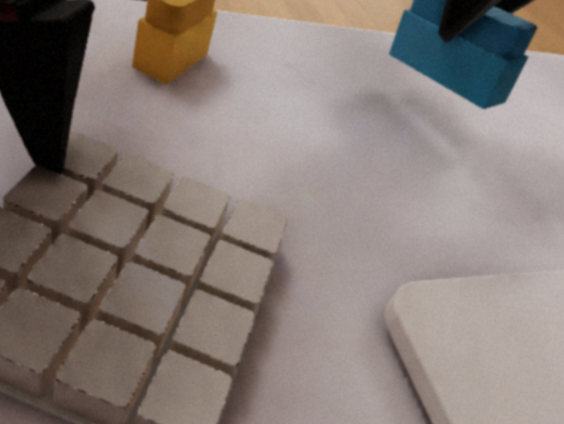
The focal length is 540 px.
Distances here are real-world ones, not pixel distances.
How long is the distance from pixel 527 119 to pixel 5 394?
1.547ft

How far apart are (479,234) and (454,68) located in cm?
12.7

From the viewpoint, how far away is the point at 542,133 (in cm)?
49.3

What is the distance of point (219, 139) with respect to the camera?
349 mm

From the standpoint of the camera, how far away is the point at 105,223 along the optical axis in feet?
0.80

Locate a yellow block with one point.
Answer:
(159, 41)

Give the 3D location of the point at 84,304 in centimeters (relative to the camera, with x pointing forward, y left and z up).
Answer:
(21.2, 7.9, -3.7)

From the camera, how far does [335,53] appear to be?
19.16 inches

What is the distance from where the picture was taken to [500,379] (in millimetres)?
259

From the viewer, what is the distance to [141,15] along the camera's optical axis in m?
0.43

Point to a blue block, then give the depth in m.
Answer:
(477, 71), 0.389 m

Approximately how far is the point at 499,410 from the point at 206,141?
0.713ft

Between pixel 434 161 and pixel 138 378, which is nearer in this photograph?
pixel 138 378

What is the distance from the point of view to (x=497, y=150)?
447 millimetres

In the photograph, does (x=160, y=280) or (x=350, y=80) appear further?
(x=350, y=80)

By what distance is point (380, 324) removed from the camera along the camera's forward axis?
28.4 cm

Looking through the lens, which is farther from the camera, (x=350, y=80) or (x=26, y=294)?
(x=350, y=80)

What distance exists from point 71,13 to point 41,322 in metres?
0.12

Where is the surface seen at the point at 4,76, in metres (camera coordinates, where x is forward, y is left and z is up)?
(0.231, 0.124, 0.060)
